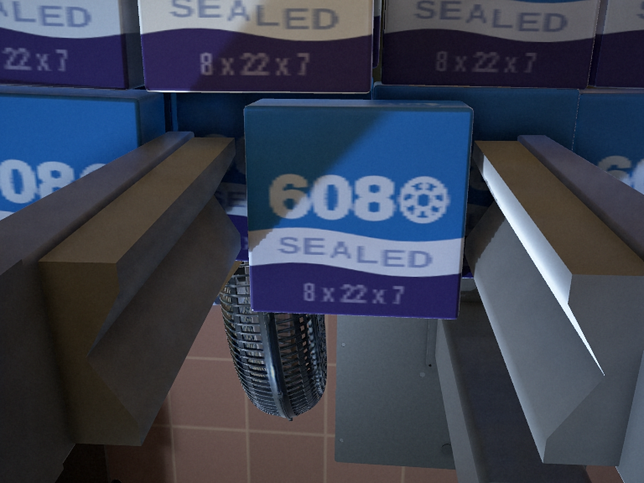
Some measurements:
Operator: Work out how far the blue box at 383,207 is from the camera's viewpoint.
Robot: Seen from the camera, the blue box at 383,207 lies at a depth of 101 mm.
Operator: From the camera, how far is the surface at 271,231?
Robot: Seen from the camera, the surface at 271,231 lies at a depth of 104 mm.
Operator: Checking: how far is the surface at 543,58 from my camera right now?
Robot: From the lens, the surface at 543,58 is about 106 mm away.
Operator: please estimate depth for the surface at 314,36
Robot: From the lens, the surface at 314,36 is about 94 mm away.
Operator: If I drew a straight line from the surface at 70,23 to the blue box at 383,207, how long would it be?
Robot: The estimated distance from the blue box at 383,207 to the surface at 70,23 is 57 mm.
Operator: Range to the surface at 278,52?
Robot: The camera is separated from the surface at 278,52 by 95 mm.
Operator: What's the as-the-crow-flies distance from the surface at 220,75 to the surface at 278,52?
Robot: Measured in 3D, the distance from the surface at 220,75 to the surface at 278,52 is 10 mm.
